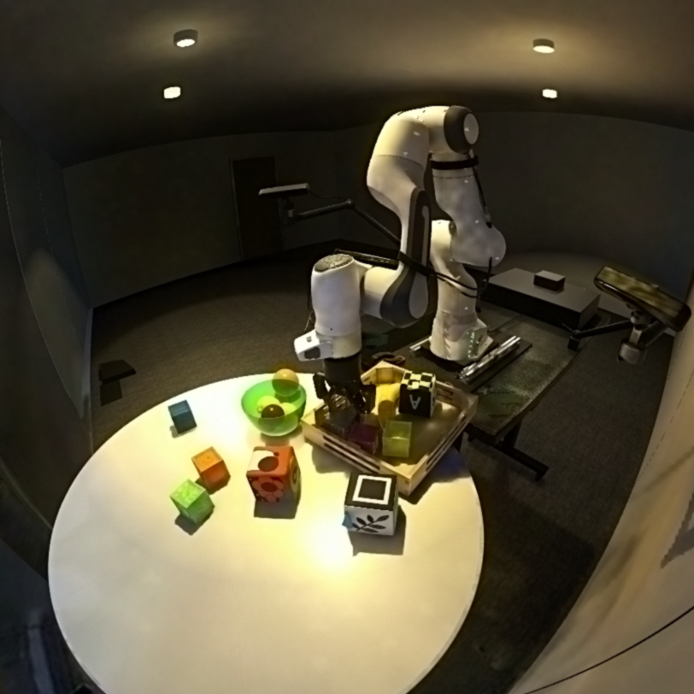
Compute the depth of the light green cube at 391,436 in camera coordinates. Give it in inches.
26.6 inches
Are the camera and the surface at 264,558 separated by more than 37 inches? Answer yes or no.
no
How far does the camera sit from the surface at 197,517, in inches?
22.0 inches
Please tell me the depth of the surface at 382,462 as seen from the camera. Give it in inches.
24.3 inches
